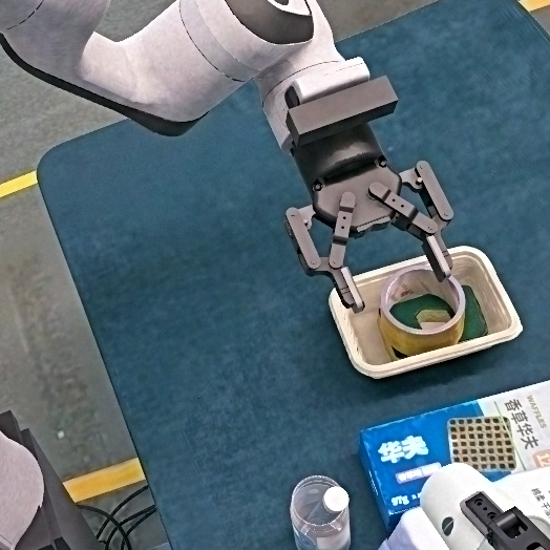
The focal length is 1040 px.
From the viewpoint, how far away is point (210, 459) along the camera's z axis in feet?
3.793

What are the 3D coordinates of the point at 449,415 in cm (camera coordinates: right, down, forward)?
(17.7, 14.3, 110.8)

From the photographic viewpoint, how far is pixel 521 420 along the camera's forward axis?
3.613ft

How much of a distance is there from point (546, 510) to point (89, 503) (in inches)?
44.04

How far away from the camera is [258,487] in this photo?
1.135 metres

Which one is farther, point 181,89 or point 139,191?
point 139,191

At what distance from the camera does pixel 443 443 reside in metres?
1.091

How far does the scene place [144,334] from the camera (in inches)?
49.19

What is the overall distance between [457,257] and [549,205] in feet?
0.563

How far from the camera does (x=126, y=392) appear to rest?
120.8cm

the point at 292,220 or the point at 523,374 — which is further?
the point at 523,374

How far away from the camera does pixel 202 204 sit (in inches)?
53.19

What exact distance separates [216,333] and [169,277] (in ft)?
0.336

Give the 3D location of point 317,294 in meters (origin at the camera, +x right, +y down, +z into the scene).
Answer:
(0.049, 0.023, 1.263)

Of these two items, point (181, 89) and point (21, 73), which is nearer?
point (181, 89)

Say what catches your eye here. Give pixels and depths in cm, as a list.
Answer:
- yellow tape roll (430, 341): 114.6 cm

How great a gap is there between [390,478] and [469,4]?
750 mm

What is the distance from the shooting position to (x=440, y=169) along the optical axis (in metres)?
1.351
